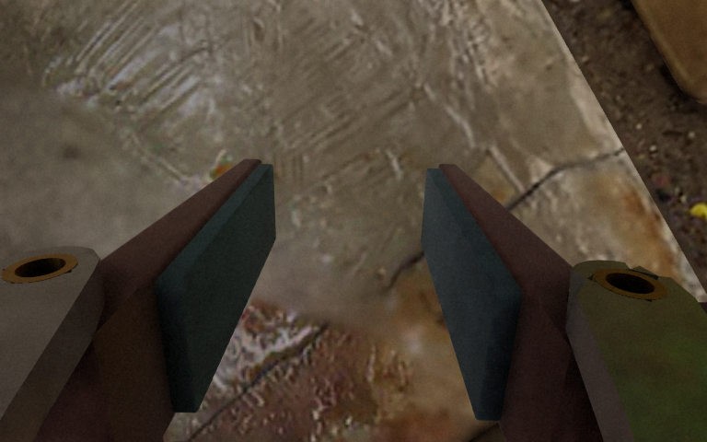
What's the range from the camera to the spot at pixel (313, 316) (inches)? Number only. 9.5
So how far away from us is the spot at pixel (286, 61) in this picture (inches)? Number only. 9.6
From where this photo was taken, how far away is the spot at pixel (5, 202) (inches)? Number only. 9.7
Along the viewing direction, how far away is the spot at pixel (687, 271) (inches)? Number only. 9.4
